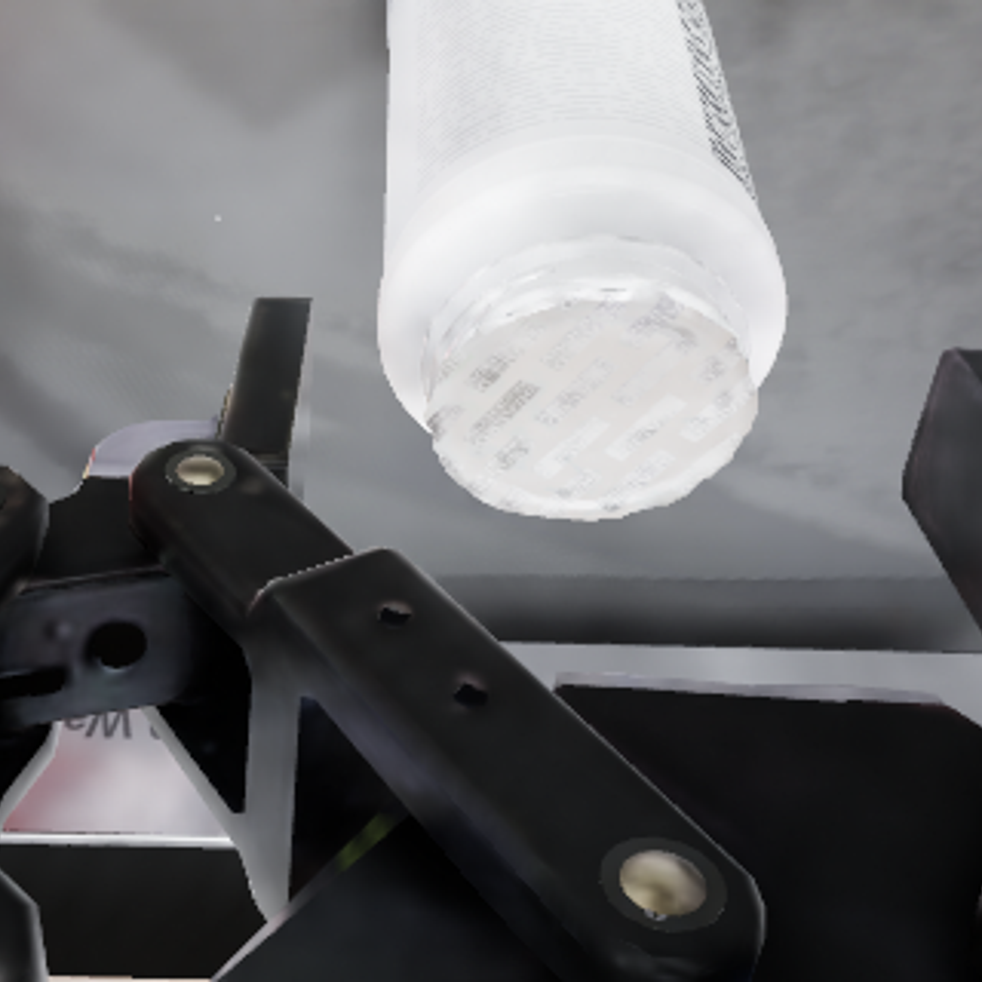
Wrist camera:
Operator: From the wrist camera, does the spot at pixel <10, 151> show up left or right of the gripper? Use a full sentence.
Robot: To reach the spot at pixel <10, 151>, the hand has to go left.
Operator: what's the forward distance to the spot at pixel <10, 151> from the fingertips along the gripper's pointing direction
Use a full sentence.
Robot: The fingertips would come level with the spot at pixel <10, 151> after a forward move of 10.3 cm.
